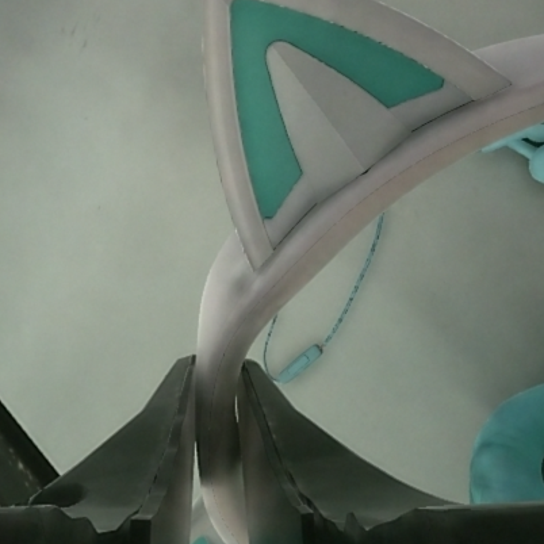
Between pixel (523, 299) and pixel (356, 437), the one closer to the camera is pixel (523, 299).
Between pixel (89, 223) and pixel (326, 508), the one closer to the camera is pixel (326, 508).
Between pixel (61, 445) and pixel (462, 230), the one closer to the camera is pixel (462, 230).
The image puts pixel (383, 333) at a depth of 264 mm.
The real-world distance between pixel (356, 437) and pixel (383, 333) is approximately 54 mm.
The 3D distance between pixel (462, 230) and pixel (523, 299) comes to 37 mm.
